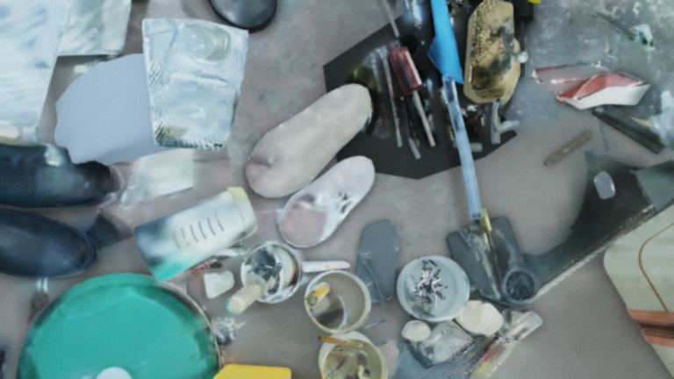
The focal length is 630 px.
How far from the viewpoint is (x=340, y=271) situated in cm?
72.3

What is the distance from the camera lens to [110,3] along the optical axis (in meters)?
0.84

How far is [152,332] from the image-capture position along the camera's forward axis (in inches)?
31.66

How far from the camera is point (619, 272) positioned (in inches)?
31.90

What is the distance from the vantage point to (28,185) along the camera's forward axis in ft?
2.65

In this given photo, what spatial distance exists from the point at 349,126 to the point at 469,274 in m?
0.26

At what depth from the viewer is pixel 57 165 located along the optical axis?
0.82 m

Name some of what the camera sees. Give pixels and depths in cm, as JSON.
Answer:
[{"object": "dark flat strip", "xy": [657, 141], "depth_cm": 90.5}, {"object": "black shoe", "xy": [45, 242], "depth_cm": 80.2}, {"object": "beige shoe sole", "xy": [319, 125], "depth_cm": 82.6}, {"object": "white container", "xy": [201, 221], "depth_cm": 77.5}]

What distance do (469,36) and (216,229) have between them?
0.45 metres

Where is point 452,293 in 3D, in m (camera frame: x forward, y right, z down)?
(0.854, 0.156, 0.141)

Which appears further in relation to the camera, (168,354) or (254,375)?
(168,354)

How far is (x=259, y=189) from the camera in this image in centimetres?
84.0

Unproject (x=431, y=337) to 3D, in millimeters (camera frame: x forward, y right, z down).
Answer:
(834, 125, 196)

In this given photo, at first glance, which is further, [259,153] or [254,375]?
[259,153]

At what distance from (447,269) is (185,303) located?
0.35 metres

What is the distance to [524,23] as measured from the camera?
2.983 ft

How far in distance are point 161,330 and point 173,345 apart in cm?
2.4
